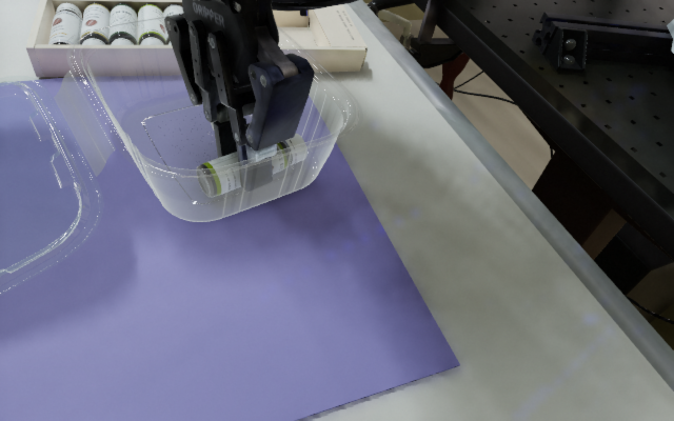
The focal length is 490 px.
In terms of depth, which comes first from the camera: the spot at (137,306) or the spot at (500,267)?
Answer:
The spot at (137,306).
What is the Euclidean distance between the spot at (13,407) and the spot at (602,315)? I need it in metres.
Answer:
Around 0.338 m.
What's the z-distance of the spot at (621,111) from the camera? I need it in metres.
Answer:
Around 0.434 m.
